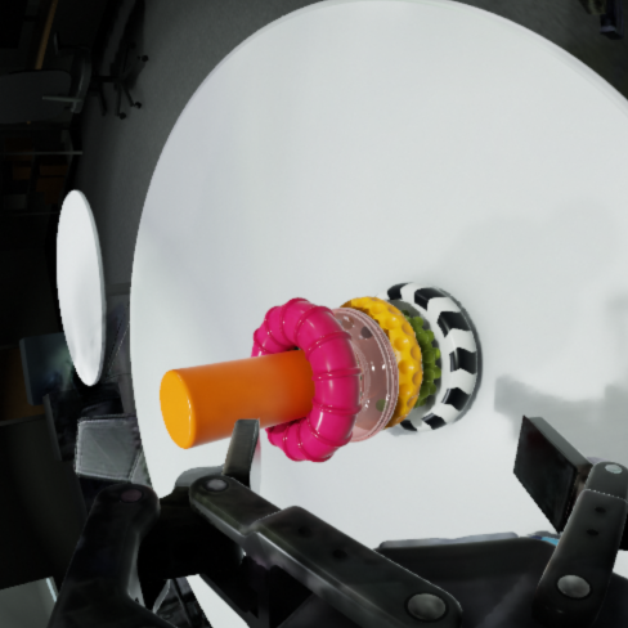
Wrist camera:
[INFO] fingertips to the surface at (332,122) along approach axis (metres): 0.280
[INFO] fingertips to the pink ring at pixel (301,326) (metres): left 0.027, up 0.010, forward 0.110
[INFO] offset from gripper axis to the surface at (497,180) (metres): right 0.096, up 0.094
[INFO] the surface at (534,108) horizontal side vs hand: right
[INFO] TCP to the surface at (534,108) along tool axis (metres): 0.132
